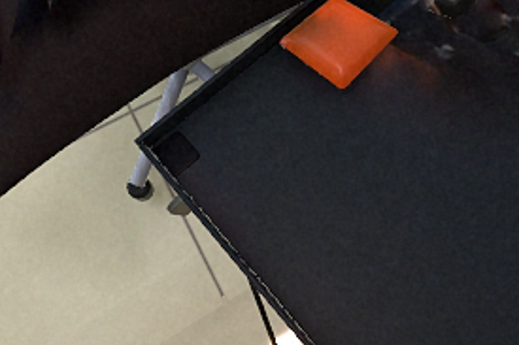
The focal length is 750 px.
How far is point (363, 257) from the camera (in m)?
0.46
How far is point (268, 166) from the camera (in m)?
0.47
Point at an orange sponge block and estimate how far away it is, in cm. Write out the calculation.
Pixel: (336, 44)
Opposite edges: (310, 67), (363, 11)
Apparent size = √((363 - 310)² + (67 - 11)²) = 77 px
Actual size ≈ 4.8 cm
Distance = focal length × actual size / apparent size = 750 × 4.8 / 77 = 46.8 cm
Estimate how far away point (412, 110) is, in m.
0.47
